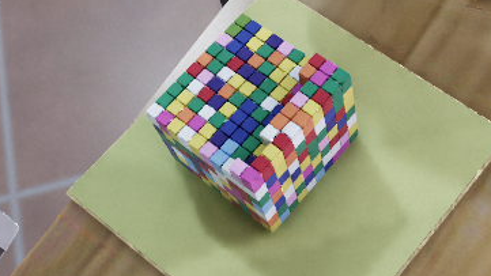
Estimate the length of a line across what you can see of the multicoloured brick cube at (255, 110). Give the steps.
Real size ≈ 9.7 cm
Opposite edges: (196, 59), (326, 172)
Size in the image = √((326 - 196)² + (172 - 59)²) = 172 px
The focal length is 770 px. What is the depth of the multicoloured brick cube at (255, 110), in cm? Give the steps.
Distance from the camera = focal length · real size / size in the image = 770 · 9.7 / 172 = 43.4 cm
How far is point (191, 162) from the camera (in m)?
0.441
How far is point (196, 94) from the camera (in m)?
0.418
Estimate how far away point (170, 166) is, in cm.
46.7
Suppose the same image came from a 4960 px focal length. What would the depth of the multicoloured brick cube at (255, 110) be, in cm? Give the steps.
Distance from the camera = focal length · real size / size in the image = 4960 · 9.7 / 172 = 279.7 cm
